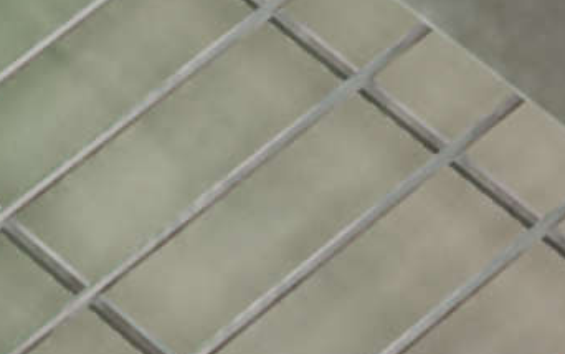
Q1. How far apart are the surface at x=468, y=298 and the sink grid @ x=280, y=19 in real space, point to point?
A1. approximately 7.3 cm

Q2. What depth would a depth sensor at the camera report for the sink grid @ x=280, y=19?
A2. approximately 88.7 cm

Q3. Quick one: depth of the surface at x=55, y=313?
A3. approximately 84.3 cm

Q4. What's the z-distance of the surface at x=468, y=298 from the camera?
A4. approximately 84.9 cm

